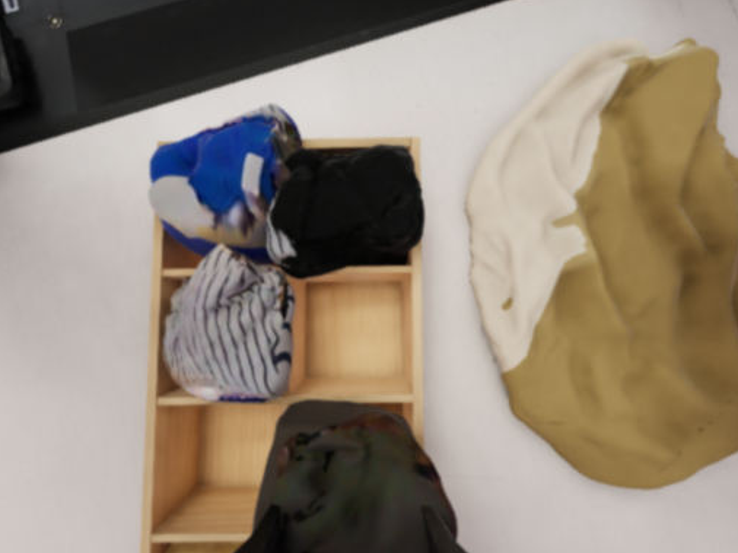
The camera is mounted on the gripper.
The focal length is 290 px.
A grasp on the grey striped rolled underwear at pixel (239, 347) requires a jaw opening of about 7 cm.
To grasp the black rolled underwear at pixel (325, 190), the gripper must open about 8 cm.
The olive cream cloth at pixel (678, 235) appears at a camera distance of 19 cm.
